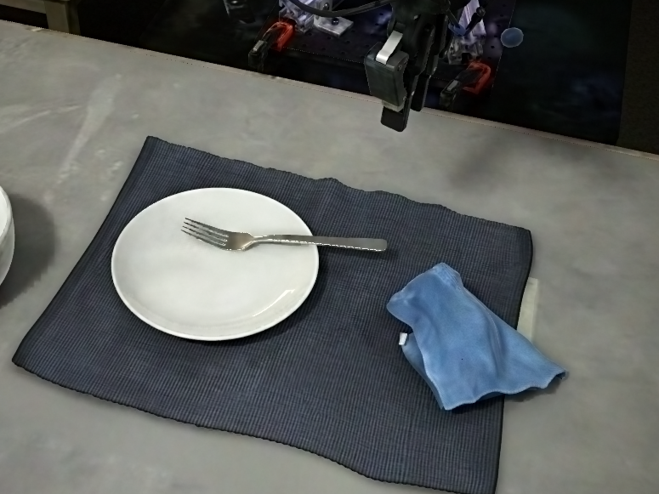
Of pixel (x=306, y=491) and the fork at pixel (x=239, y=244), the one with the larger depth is the fork at pixel (x=239, y=244).
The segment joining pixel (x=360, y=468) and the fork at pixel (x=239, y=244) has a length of 10.5 inches.
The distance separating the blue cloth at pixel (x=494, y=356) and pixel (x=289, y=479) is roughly 8.0 inches.
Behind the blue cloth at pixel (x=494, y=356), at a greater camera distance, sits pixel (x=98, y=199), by 6.9 inches.
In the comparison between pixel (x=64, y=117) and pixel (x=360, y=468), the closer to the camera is pixel (x=360, y=468).
